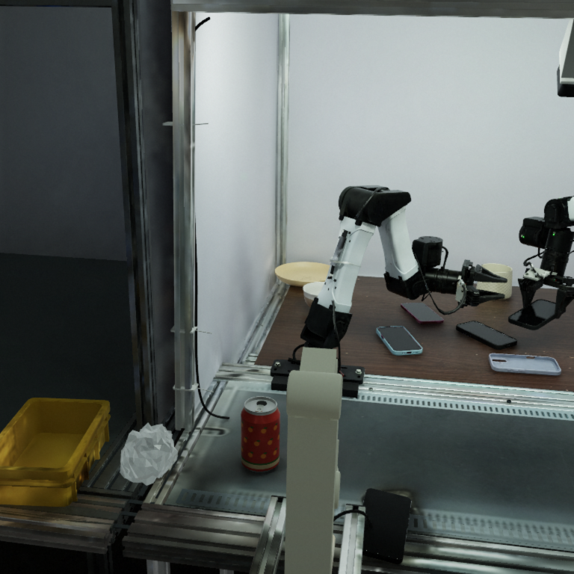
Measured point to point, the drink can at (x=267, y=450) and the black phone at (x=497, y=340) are 0.79 m apart.
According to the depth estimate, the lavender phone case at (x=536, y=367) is 1.57 m from the camera.
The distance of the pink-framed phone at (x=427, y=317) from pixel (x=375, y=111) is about 0.66 m.
